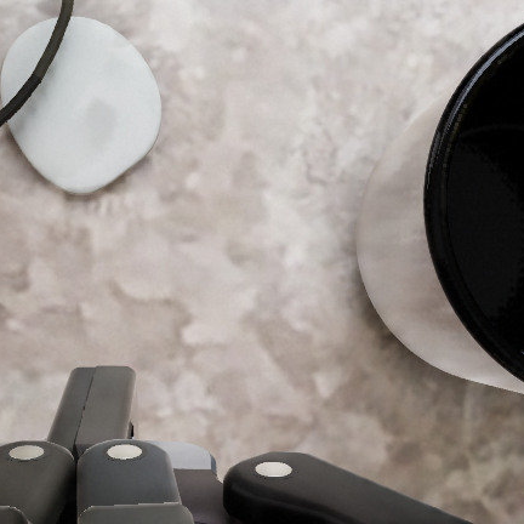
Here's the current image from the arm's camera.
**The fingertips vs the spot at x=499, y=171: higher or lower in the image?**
Lower

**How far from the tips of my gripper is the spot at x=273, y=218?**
12.8 cm

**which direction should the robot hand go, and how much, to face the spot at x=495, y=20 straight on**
Right by 10.0 cm, up by 6.8 cm

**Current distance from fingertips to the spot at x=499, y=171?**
15.6 cm

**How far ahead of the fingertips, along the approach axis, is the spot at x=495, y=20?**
13.6 cm

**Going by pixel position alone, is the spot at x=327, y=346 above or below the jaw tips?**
Above

